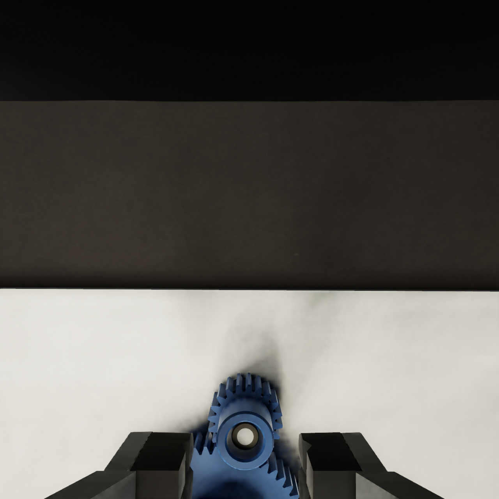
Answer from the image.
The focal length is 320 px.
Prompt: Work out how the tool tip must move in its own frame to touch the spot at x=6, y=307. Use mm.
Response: Move the gripper 79 mm left, 34 mm up and 26 mm forward.

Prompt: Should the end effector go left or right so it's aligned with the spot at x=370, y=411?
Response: My answer: right.

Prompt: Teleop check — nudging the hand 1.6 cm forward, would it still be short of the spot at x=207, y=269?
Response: Yes.

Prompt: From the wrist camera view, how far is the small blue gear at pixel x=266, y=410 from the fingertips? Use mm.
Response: The gap is 15 mm.

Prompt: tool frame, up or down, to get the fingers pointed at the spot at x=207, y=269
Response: To aim directly at the spot at x=207, y=269, the end effector must shift, in its own frame, up.

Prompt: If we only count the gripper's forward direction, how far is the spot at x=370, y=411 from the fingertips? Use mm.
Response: Close to 26 mm.

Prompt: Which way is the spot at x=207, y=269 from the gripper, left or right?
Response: For the spot at x=207, y=269, it's left.

